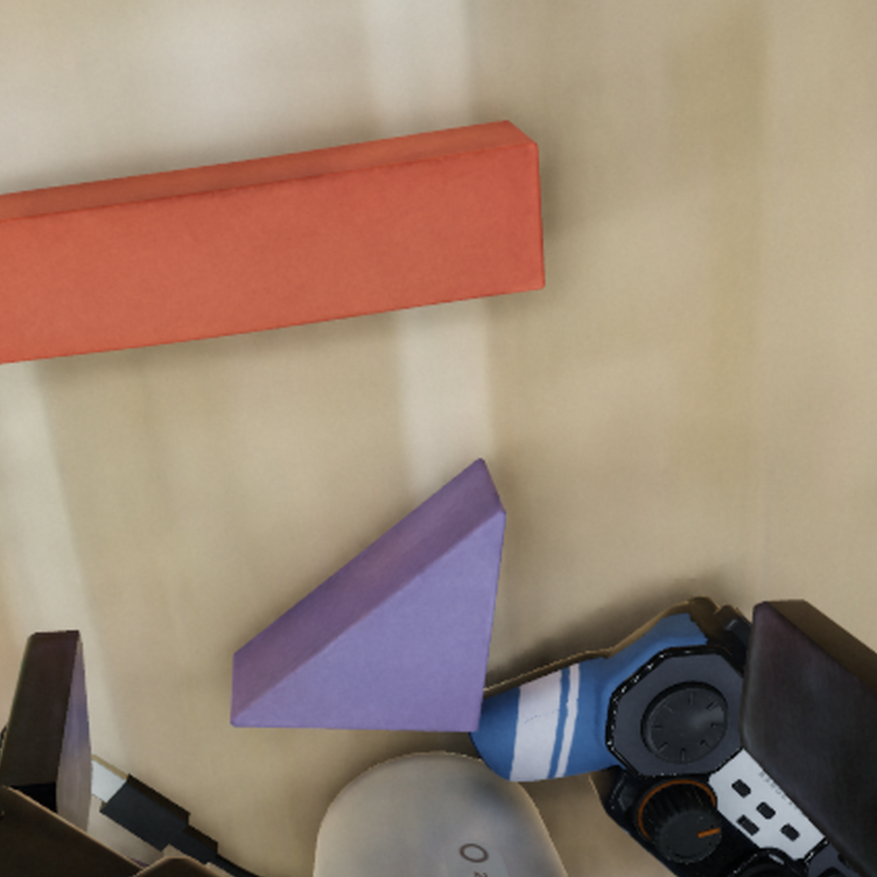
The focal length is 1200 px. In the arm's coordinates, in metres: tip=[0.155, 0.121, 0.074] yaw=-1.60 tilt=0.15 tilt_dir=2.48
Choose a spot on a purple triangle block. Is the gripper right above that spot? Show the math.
Purple triangle block: at (370, 658)
Where the gripper would land: (343, 317)
Error right in the picture ≈ 0.011 m
Error up in the picture ≈ -0.102 m
Picture right, in the arm's axes = (cos(yaw), sin(yaw)) = (cos(-1.60), sin(-1.60)) = (-0.029, -1.000)
Picture up, in the arm's axes = (-sin(yaw), cos(yaw)) = (1.000, -0.029)
Move = error right × picture right + error up × picture up = 0.011 × (-0.029, -1.000) + (-0.102) × (1.000, -0.029) = (-0.102, -0.008) m
New position = tip + move = (0.155, 0.121) + (-0.102, -0.008) = (0.053, 0.113) m
Distance to move = √((-0.102)² + (-0.008)²) = 0.102 m
Lined up (within 0.02 m)? 0.102 ≥ 0.02, so no
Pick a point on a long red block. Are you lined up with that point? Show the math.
Long red block: at (405, 249)
Where the gripper would land: (343, 317)
Error right in the picture ≈ 0.014 m
Error up in the picture ≈ 0.017 m
Picture right, in the arm's axes = (cos(yaw), sin(yaw)) = (cos(-1.60), sin(-1.60)) = (-0.029, -1.000)
Picture up, in the arm's axes = (-sin(yaw), cos(yaw)) = (1.000, -0.029)
Move = error right × picture right + error up × picture up = 0.014 × (-0.029, -1.000) + 0.017 × (1.000, -0.029) = (0.017, -0.014) m
New position = tip + move = (0.155, 0.121) + (0.017, -0.014) = (0.172, 0.107) m
Distance to move = √(0.017² + (-0.014)²) = 0.022 m
Lined up (within 0.02 m)? 0.022 ≥ 0.02, so no
